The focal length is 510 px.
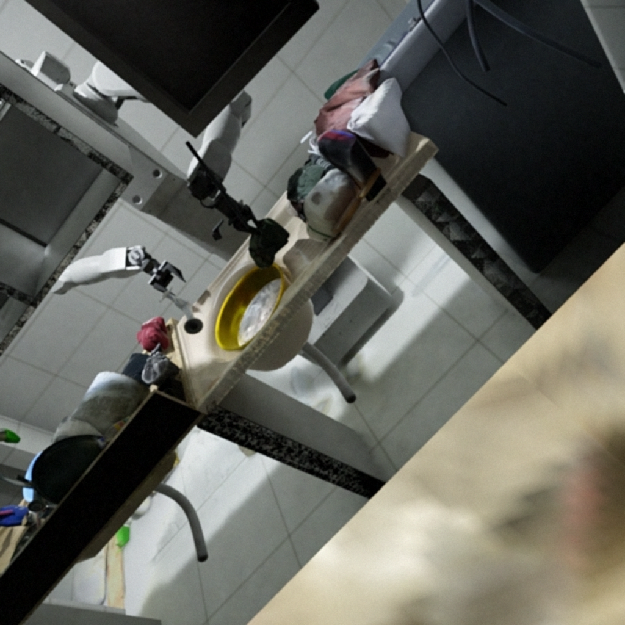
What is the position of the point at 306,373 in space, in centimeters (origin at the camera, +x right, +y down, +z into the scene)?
(-3.1, 32.3, 269.5)

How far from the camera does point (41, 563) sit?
1594mm

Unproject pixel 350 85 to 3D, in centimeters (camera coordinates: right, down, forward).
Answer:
(10.4, -61.9, 138.3)

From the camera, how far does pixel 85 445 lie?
1478 millimetres

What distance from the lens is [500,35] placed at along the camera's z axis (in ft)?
4.69

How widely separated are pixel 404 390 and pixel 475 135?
3.534ft

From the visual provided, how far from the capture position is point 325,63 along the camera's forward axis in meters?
2.92

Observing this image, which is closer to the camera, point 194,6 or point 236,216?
point 194,6

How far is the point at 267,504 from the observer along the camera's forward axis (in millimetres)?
2428

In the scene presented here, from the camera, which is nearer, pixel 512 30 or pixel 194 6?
pixel 194 6

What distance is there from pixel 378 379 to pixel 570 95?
4.332ft

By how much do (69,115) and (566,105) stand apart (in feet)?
4.78

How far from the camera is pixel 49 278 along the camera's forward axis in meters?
1.18

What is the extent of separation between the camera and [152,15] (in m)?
1.09

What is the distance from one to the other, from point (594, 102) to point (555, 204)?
341 mm

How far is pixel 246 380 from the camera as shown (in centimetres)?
184.4

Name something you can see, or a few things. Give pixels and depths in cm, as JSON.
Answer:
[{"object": "white cloth", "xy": [375, 119], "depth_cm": 132.5}, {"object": "dark green garment", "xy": [271, 242], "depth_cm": 153.9}]

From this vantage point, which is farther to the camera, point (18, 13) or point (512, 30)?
point (18, 13)
